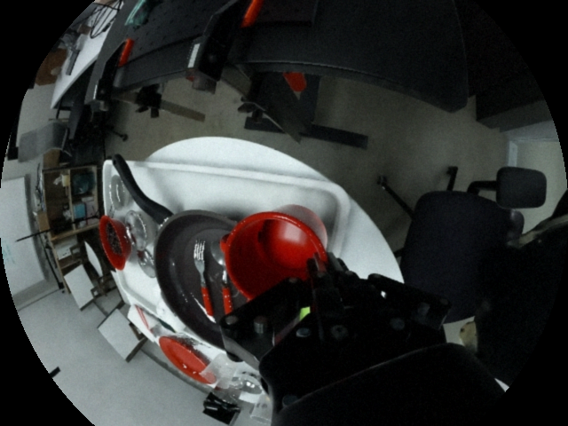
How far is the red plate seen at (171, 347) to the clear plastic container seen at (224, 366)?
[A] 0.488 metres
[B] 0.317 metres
[B] 0.317 metres
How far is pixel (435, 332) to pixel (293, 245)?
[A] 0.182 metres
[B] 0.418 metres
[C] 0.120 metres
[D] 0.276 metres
[A] 0.182 metres
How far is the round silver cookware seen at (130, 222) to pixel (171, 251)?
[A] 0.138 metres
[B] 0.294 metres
[A] 0.138 metres
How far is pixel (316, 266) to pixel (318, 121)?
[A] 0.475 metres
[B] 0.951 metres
[B] 0.951 metres
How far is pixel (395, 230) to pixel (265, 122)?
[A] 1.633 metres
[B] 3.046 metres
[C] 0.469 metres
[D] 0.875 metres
[D] 0.875 metres
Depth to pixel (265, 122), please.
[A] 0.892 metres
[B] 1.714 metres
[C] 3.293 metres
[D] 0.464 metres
[A] 0.892 metres
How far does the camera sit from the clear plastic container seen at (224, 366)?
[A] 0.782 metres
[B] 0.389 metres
[B] 0.389 metres
